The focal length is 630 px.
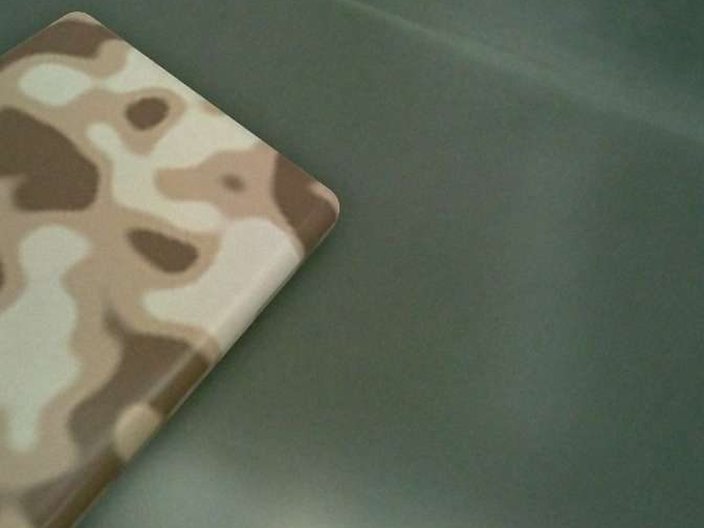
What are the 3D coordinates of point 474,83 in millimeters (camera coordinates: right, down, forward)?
(34, -51, 181)

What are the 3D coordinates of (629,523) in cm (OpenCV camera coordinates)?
(5.5, 5.2, 13.2)

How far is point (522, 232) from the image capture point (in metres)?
0.160

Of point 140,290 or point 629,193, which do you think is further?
point 629,193

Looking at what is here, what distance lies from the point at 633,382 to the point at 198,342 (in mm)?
100

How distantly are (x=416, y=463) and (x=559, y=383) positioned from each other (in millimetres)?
40

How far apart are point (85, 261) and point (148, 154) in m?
0.027

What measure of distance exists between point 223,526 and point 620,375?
95 mm

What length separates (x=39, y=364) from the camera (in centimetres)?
9.8

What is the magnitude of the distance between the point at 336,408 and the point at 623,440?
64 millimetres

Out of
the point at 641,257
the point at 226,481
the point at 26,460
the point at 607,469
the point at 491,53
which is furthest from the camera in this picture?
the point at 491,53

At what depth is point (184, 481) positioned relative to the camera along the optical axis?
110 mm

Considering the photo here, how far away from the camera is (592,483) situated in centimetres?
13.4

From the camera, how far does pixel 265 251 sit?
120 millimetres

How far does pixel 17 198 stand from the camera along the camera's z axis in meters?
0.110

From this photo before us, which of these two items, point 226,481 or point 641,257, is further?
point 641,257

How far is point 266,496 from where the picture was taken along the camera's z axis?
114 mm

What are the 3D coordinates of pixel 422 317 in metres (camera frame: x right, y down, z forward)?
(0.015, 0.012, 0.141)

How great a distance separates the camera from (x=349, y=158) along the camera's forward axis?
156mm

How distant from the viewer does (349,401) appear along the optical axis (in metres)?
0.127

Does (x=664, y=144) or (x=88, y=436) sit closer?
(x=88, y=436)

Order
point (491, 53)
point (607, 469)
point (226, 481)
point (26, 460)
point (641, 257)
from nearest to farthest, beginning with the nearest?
point (26, 460)
point (226, 481)
point (607, 469)
point (641, 257)
point (491, 53)
